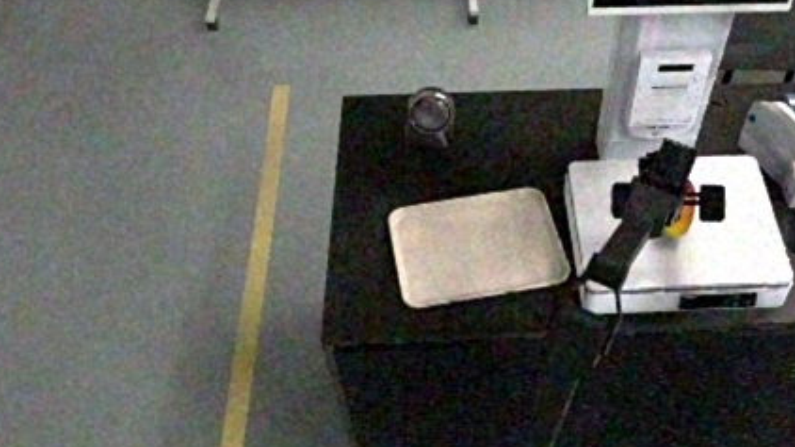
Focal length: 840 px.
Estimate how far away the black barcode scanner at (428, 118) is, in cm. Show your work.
True span ~ 9.5 cm
Opposite edges: (406, 118), (454, 118)
Span in the image = 454 - 406 = 48 px
Distance = focal length * true span / span in the image = 840 * 9.5 / 48 = 166.2 cm
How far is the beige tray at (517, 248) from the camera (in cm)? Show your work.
True span ~ 31.4 cm
Opposite edges: (395, 260), (557, 232)
Span in the image = sqrt((557 - 395)**2 + (260 - 232)**2) = 164 px
Distance = focal length * true span / span in the image = 840 * 31.4 / 164 = 160.8 cm
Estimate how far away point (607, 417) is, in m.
1.764
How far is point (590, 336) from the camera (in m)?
1.056
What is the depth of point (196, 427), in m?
2.218
